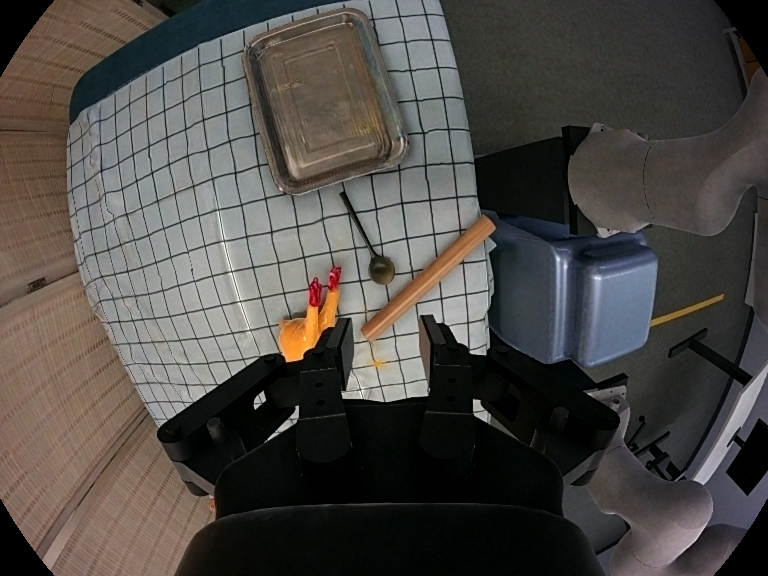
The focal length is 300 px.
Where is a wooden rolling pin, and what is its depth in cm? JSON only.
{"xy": [383, 318], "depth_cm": 41.4}
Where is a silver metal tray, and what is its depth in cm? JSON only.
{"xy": [365, 120], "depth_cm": 35.2}
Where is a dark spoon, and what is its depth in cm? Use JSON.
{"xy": [383, 273], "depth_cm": 41.3}
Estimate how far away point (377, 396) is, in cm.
48.0
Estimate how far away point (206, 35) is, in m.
0.288
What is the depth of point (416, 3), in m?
0.296
